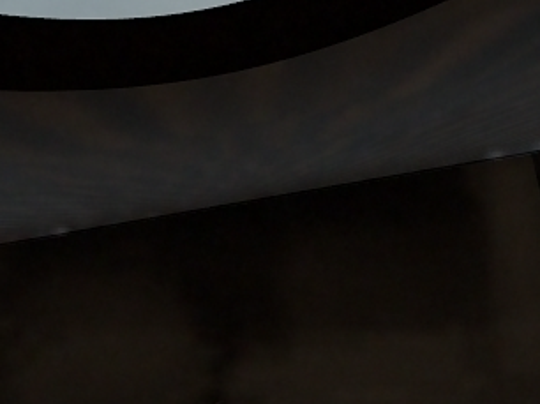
Question: Looking at this photo, what's the depth of the spot at x=357, y=207? Report lengths in centimeters. No need to be exact.
Answer: 14 cm.

Question: How far is the spot at x=277, y=309 to the spot at x=357, y=207? Report lengths in centimeters. No need to be exact.
Answer: roughly 5 cm

Question: The spot at x=166, y=366 closer than 8.9 cm to the lens? True or false?
Answer: False

Question: Looking at this photo, what's the depth of the spot at x=350, y=200? Report lengths in centimeters. No need to be exact.
Answer: 14 cm or so.

Question: Depth estimate for the spot at x=438, y=184, please. Report lengths in centimeters. No need to be exact.
Answer: It's roughly 14 cm from the lens.

Question: Give me the range from the camera to the spot at x=277, y=309. Report lengths in centimeters. No need to be exact.
Answer: Depth: 13 cm.

